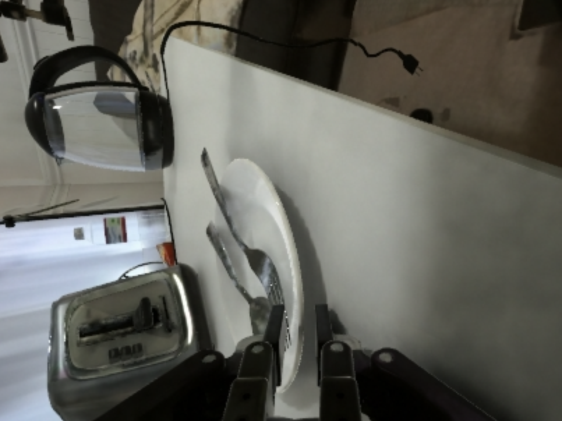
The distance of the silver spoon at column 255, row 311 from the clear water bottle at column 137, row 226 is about 60.4 cm.
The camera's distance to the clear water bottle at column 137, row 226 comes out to 75.6 cm.
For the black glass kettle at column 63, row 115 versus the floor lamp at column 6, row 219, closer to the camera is the black glass kettle.
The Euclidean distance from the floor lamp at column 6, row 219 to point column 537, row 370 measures 150.2 cm.
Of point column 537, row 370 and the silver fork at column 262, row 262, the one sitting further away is the silver fork at column 262, row 262.
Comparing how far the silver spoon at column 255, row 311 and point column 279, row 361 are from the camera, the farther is the silver spoon at column 255, row 311.
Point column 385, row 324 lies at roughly 12.8 cm from the camera.
